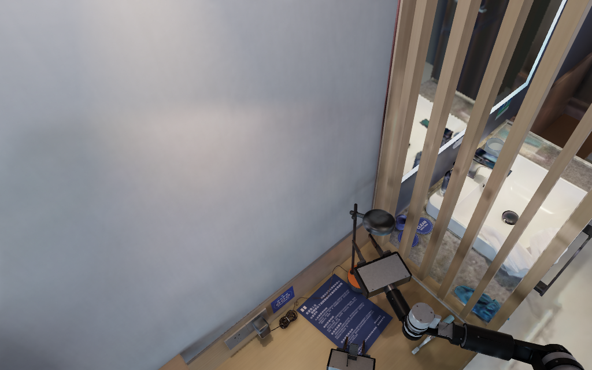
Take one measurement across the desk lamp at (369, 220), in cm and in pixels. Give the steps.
True size ~ 12.8 cm
Endpoints: (353, 222), (394, 217)
Size in pixels = sqrt((394 - 353)**2 + (222 - 217)**2) = 41 px
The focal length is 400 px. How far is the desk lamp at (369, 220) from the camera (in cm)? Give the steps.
Distance from the camera = focal length * true size / size in pixels = 400 * 12.8 / 41 = 124.9 cm
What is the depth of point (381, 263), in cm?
115.1
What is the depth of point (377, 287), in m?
1.108
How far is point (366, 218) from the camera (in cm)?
118.1
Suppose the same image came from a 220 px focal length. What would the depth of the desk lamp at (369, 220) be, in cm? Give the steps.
Distance from the camera = focal length * true size / size in pixels = 220 * 12.8 / 41 = 68.7 cm
